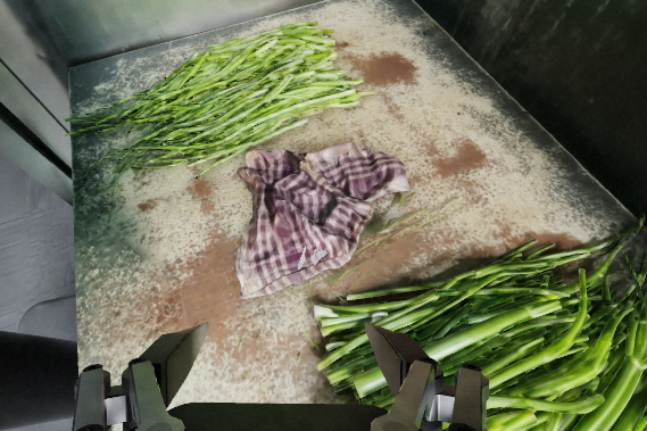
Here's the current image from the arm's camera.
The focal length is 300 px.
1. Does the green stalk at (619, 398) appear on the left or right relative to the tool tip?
right
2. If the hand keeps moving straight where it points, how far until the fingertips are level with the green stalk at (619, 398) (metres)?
approx. 0.055 metres
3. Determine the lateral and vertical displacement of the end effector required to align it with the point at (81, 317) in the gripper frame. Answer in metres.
left by 0.231 metres / down by 0.055 metres
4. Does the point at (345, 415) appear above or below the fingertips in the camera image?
below
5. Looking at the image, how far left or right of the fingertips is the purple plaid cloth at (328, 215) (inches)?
right by 1.8 inches
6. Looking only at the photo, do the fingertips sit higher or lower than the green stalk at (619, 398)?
higher
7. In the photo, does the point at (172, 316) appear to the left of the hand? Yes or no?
yes
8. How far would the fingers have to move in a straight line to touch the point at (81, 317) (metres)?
approx. 0.285 metres
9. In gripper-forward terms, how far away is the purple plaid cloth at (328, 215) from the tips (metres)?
approx. 0.200 metres
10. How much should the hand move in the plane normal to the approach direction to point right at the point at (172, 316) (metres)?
left by 0.129 metres / down by 0.052 metres
